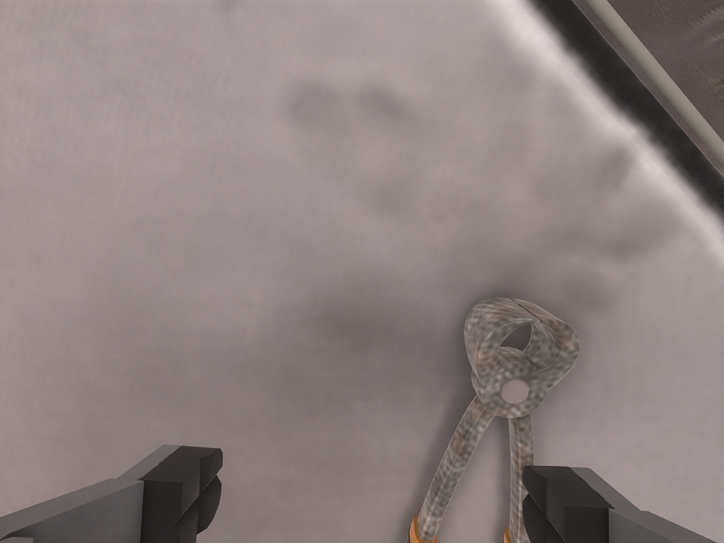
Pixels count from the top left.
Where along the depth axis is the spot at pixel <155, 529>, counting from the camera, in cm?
6.4 cm

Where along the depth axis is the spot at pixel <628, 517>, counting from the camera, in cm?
5.8 cm

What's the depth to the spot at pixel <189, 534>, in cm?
6.7 cm

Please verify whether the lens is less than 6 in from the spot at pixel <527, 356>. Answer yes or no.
yes

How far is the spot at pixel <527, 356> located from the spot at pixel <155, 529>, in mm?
112 mm

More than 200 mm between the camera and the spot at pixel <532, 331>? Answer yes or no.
no

